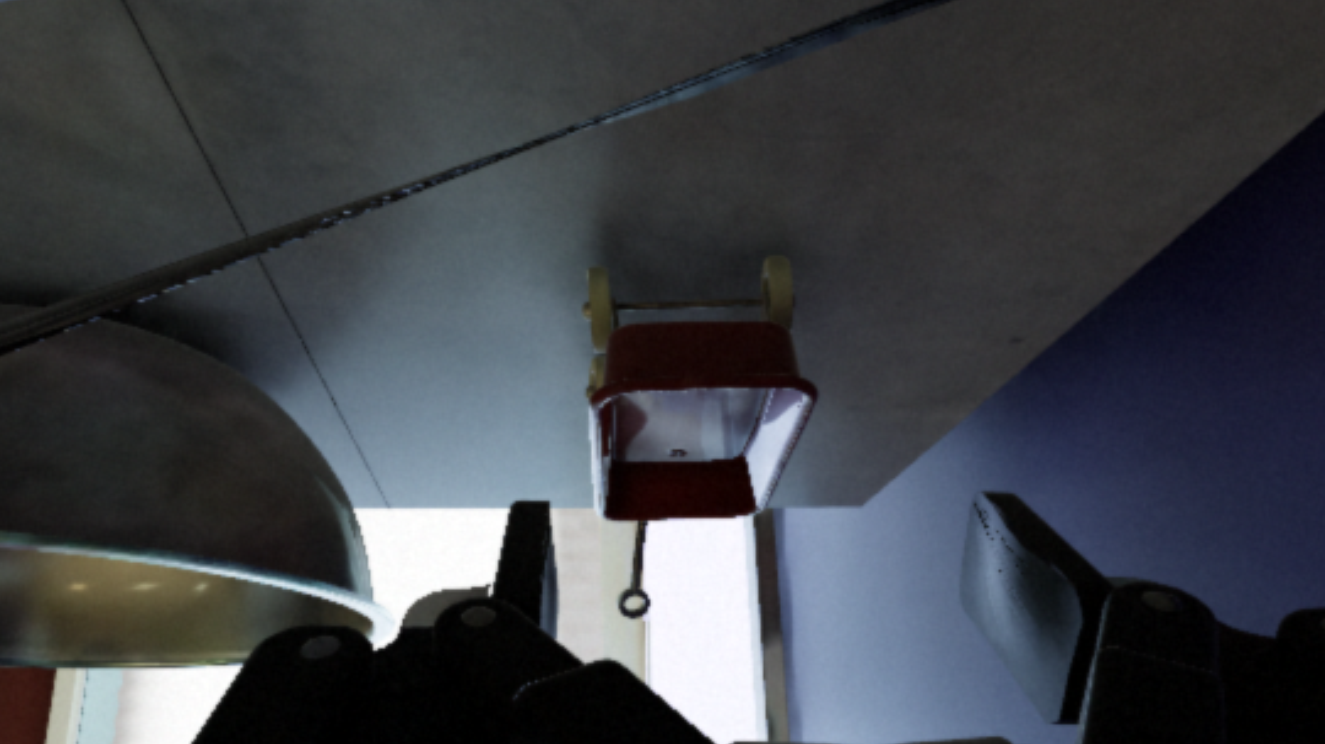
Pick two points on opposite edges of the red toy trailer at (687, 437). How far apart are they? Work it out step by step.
True size ≈ 5.1 cm
Edge pixels: (591, 443), (802, 431)
Apparent size = sqrt((802 - 591)^2 + (443 - 431)^2) = 211 px
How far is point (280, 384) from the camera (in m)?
0.298
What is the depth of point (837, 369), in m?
0.299
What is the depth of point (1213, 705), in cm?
9.2
